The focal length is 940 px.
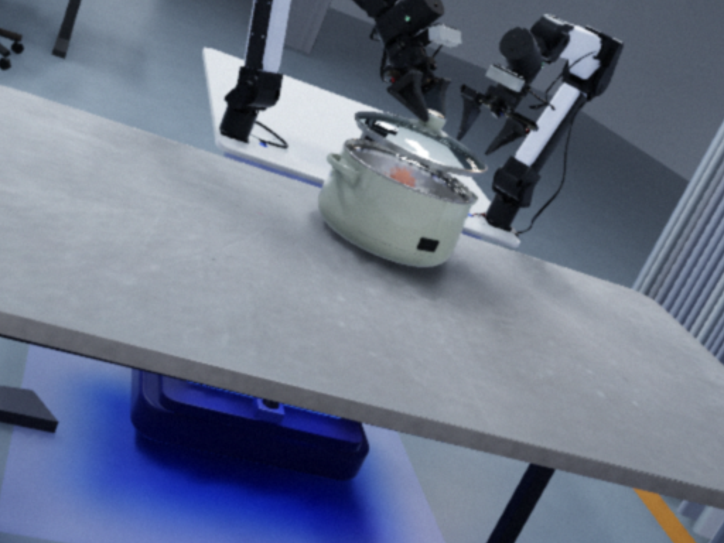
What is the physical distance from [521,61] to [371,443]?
124.9cm

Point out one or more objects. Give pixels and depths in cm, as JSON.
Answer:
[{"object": "clear glass lid", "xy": [454, 154], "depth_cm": 148.4}, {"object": "green pot", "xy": [388, 197], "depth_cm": 146.6}]

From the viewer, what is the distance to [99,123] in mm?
1579

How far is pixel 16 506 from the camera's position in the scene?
1790mm

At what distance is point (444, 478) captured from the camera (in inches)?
99.78

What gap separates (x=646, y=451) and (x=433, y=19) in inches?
29.64

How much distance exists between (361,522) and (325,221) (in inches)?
36.79

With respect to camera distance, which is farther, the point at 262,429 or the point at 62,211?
the point at 262,429

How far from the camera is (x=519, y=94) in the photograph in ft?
5.592

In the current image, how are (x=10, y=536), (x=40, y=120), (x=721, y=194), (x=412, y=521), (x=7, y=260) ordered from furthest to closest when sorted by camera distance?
(x=721, y=194), (x=412, y=521), (x=10, y=536), (x=40, y=120), (x=7, y=260)

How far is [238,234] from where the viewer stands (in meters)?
1.372

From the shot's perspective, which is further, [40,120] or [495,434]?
[40,120]

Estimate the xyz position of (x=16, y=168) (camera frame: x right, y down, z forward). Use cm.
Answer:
(-46.6, -13.8, 125.8)

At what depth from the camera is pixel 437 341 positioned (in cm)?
130.6

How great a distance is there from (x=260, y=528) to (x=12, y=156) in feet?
3.472

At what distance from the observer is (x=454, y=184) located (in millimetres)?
1642

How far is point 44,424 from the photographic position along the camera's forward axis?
2017 mm

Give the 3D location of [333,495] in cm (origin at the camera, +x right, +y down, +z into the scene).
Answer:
(-6.9, 53.4, 225.0)
